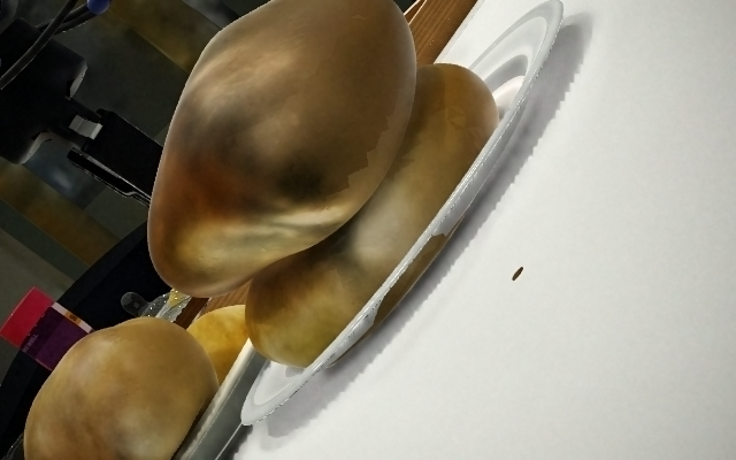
Relative to the camera, is pixel x=707, y=117 farther off than the white plate at x=499, y=67? (Y/N)
N.
Is pixel x=399, y=109 less than 190 millimeters away from where the picture was taken? (Y/N)
N.
What distance separates pixel x=631, y=188 from the camera, in mm? Leave out the unit.
310
Compare the depth of pixel x=54, y=459 and pixel x=263, y=207; which is closer to the camera?
pixel x=263, y=207
How far is pixel x=186, y=271 from me, looking through this camera, in mm? Leave out the unit.
466
